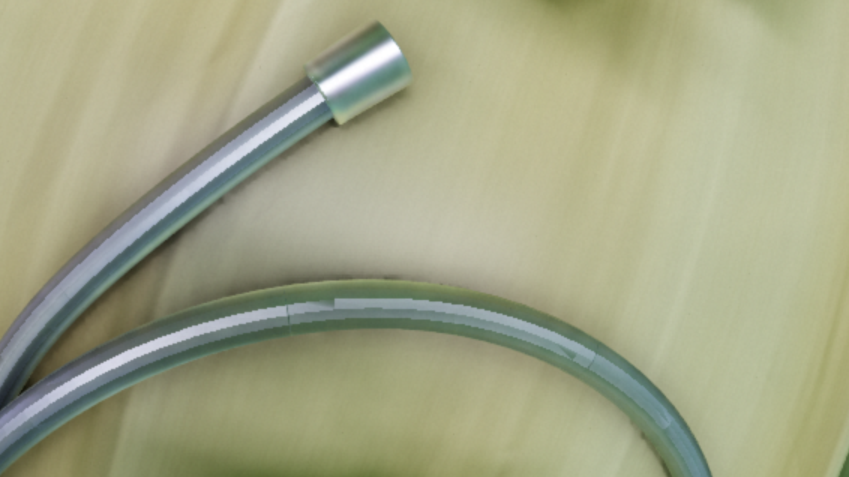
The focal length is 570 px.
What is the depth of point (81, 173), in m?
0.16
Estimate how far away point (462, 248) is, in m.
0.18
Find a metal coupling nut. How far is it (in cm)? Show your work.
Location: (353, 57)
Edge pixels: (322, 95), (398, 45)
Apparent span = sqrt((398 - 322)^2 + (95 - 45)^2) = 91 px
Actual span: about 2.5 cm
Depth = focal length * actual span / apparent span = 570 * 2.5 / 91 = 15.7 cm
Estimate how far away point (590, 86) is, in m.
0.19
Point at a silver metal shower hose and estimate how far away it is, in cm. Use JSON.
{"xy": [431, 308], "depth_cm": 16.4}
